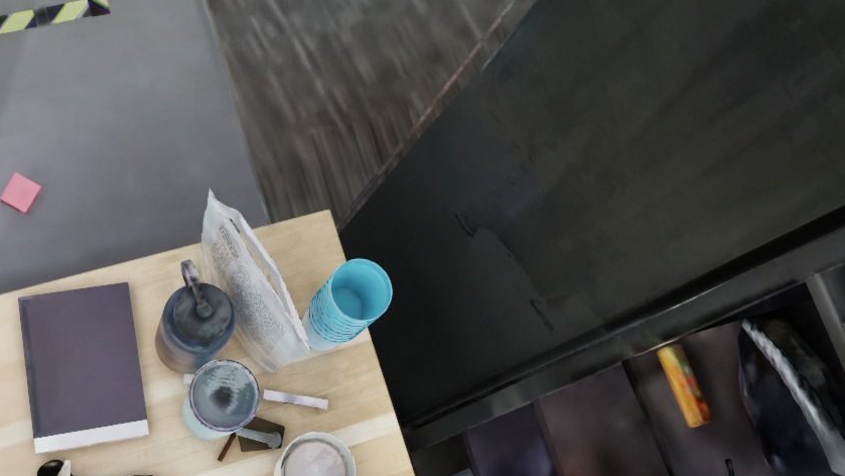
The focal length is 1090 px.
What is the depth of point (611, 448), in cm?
181.1
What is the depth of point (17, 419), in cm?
144.1
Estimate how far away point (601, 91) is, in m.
1.288
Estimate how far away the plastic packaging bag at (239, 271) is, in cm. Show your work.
Physical span ≈ 22.3 cm
Edge pixels: (206, 209), (288, 363)
Span in pixels = sqrt((288 - 206)^2 + (363 - 209)^2) = 174 px
Distance = focal length * physical span / span in pixels = 1090 * 22.3 / 174 = 139.7 cm
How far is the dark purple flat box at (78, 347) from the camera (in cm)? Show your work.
Physical span ≈ 21.0 cm
Edge pixels: (70, 289), (92, 444)
Span in pixels = sqrt((92 - 70)^2 + (444 - 289)^2) = 157 px
Distance = focal length * physical span / span in pixels = 1090 * 21.0 / 157 = 145.8 cm
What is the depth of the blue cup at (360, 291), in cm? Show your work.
Physical span ≈ 8.0 cm
Edge pixels: (360, 259), (360, 322)
Span in pixels = 322 - 259 = 63 px
Distance = focal length * physical span / span in pixels = 1090 * 8.0 / 63 = 138.4 cm
